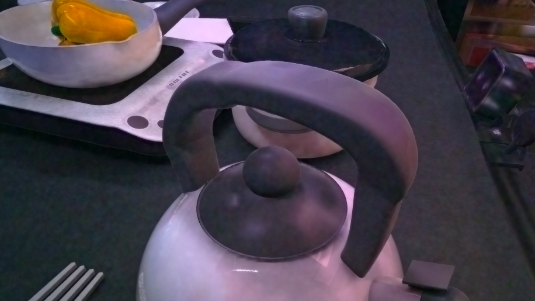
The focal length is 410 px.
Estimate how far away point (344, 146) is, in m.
0.110
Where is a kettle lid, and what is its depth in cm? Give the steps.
Position in the image: (305, 200)
Endpoints: (244, 255), (299, 161)
Apparent size = sqrt((299 - 244)**2 + (255 - 161)**2) = 109 px
True size ~ 3.8 cm
Depth = focal length * true size / apparent size = 410 * 3.8 / 109 = 14.3 cm
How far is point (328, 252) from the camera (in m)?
0.143
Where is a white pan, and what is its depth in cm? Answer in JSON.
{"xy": [85, 63], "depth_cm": 26.9}
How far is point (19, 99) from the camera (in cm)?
28.2
